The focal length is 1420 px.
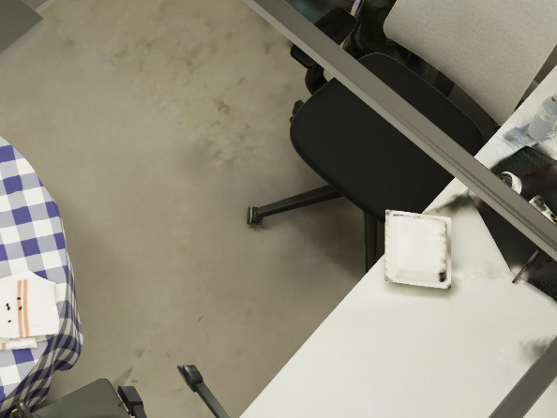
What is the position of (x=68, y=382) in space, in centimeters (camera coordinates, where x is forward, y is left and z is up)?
(403.0, 59.5, -49.4)

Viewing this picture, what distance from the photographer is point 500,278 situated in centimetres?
357.2

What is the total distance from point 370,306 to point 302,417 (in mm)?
341

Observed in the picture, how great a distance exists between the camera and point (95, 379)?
4048 millimetres

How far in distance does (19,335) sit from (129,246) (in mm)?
1009

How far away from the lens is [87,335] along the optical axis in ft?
13.465

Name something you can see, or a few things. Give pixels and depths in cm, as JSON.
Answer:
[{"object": "white square container", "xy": [427, 245], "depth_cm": 349.0}, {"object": "water bottle", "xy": [542, 120], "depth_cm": 371.2}]

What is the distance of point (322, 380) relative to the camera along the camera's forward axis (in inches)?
132.41

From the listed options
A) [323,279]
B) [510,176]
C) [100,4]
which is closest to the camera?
[510,176]

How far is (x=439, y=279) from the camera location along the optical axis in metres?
3.478

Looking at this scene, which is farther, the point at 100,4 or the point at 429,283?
the point at 100,4

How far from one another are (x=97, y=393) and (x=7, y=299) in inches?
11.94

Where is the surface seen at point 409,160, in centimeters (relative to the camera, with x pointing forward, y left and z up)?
(400.8, -37.0, 13.7)

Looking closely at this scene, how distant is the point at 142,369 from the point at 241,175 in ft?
2.357

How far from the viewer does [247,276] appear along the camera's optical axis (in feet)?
14.028

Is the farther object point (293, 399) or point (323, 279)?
point (323, 279)

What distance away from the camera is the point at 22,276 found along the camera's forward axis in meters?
3.334

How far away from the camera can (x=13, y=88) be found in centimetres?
442.7
